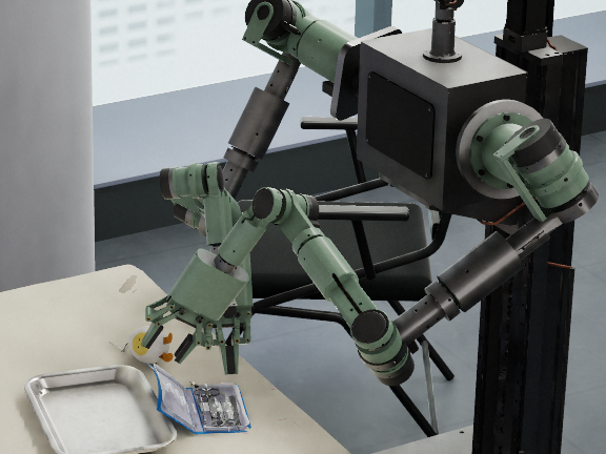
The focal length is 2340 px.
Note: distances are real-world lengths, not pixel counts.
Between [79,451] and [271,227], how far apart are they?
1574 mm

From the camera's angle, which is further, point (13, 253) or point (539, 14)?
point (13, 253)

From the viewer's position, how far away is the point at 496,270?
3691mm

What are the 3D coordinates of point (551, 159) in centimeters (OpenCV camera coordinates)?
(38.9, -10.6, 366.5)

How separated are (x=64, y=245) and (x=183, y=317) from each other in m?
1.574

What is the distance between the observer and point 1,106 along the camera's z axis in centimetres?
514.6

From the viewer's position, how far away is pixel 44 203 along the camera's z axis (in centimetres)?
533.9

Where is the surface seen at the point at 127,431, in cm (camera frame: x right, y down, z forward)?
(-29.5, 34.5, 393.9)

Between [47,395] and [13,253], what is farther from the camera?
[13,253]

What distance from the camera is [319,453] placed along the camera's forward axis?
388.8cm

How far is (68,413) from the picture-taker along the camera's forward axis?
399.1 cm

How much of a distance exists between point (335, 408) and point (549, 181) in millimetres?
2018

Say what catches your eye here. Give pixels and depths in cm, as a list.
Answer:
- surgical instrument pack (170,392): 398.0 cm

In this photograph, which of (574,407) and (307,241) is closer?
(307,241)

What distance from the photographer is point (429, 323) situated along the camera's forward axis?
3697 mm

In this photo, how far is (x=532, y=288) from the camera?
426.2 cm

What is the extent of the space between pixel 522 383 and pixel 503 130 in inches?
26.11

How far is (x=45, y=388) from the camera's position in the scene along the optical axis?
4.063 metres
